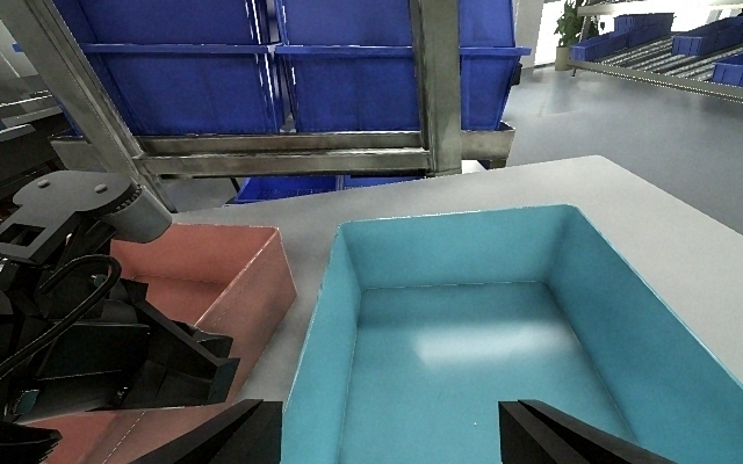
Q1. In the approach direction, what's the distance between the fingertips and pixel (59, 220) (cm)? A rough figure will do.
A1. ~3 centimeters.

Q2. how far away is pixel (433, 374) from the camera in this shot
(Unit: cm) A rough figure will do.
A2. ~26 centimeters.

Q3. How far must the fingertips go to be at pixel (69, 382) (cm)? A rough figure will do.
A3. ~14 centimeters.

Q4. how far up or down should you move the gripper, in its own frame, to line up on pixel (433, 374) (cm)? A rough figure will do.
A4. Down by 5 centimeters.

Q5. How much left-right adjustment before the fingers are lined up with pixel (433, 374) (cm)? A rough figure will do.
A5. Right by 5 centimeters.

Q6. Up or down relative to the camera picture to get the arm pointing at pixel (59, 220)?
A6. Up.

